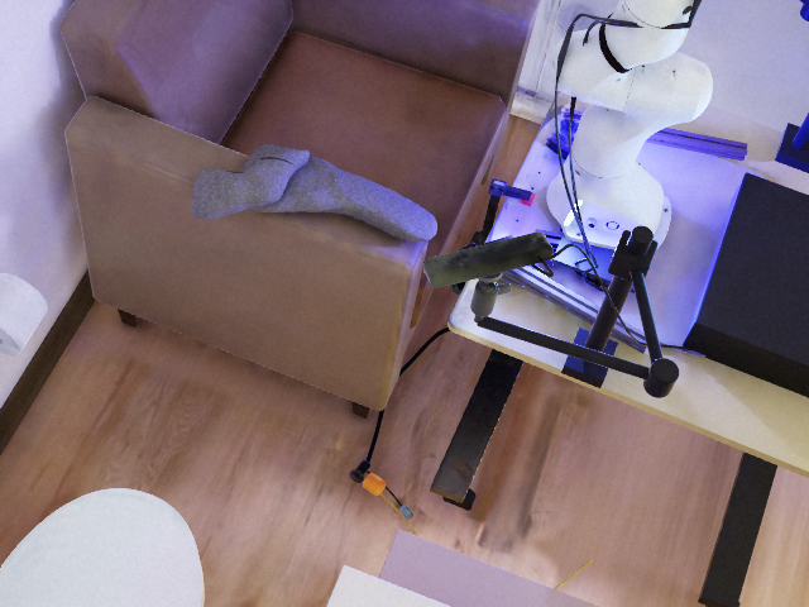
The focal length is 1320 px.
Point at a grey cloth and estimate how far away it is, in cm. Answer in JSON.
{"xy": [291, 177], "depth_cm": 237.3}
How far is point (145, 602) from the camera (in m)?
2.226
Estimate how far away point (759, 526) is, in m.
2.820
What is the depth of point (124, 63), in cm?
238.3
